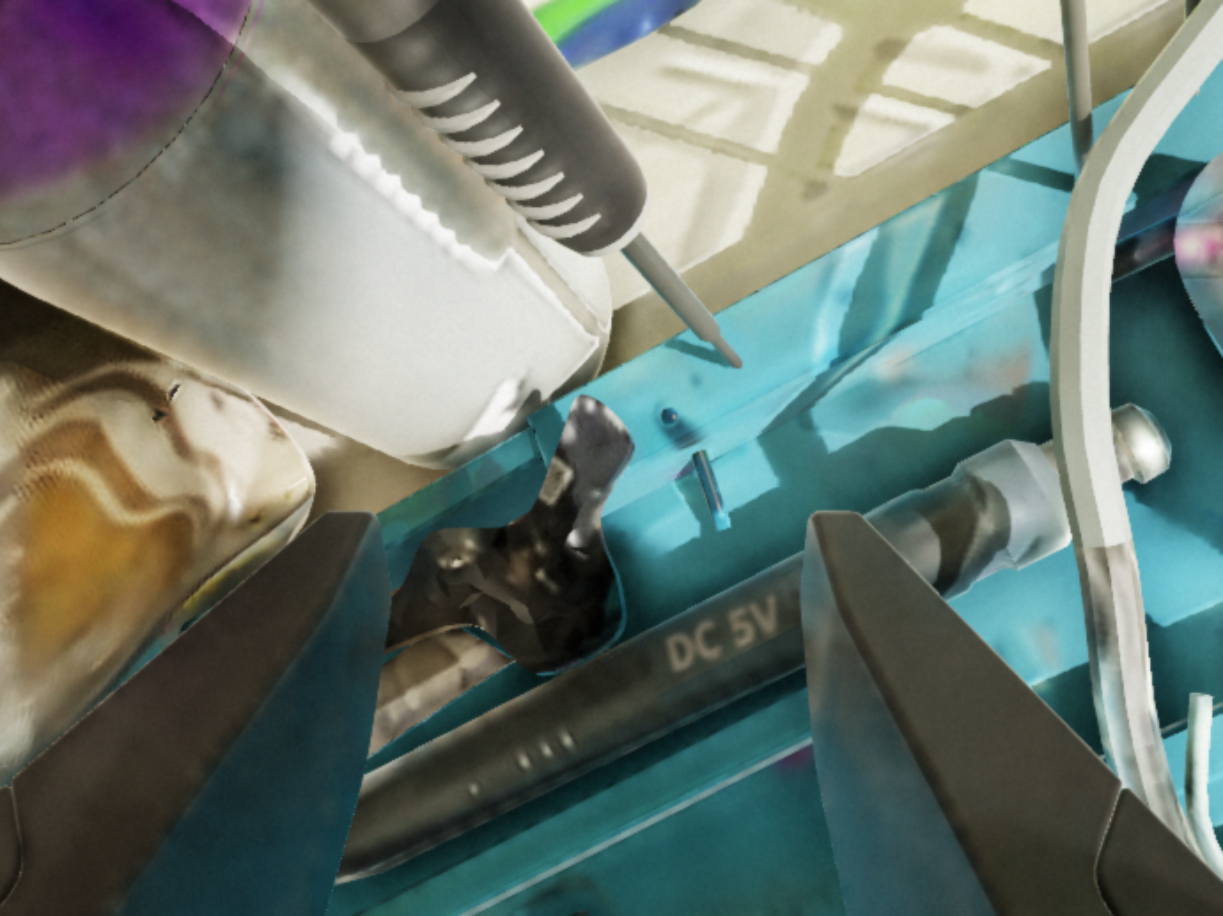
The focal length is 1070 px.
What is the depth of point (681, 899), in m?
0.130
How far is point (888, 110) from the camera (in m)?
0.151
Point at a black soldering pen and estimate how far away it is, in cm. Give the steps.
Position in the image: (389, 831)
Endpoints: (550, 680), (595, 768)
Size in pixels = sqrt((595 - 550)^2 + (768 - 680)^2) = 99 px
Physical size: about 1.2 cm
Distance from the camera = focal length * physical size / size in pixels = 1070 * 1.2 / 99 = 13.0 cm
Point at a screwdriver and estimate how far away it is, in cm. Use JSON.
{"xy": [442, 52], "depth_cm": 7.6}
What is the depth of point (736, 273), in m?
0.152
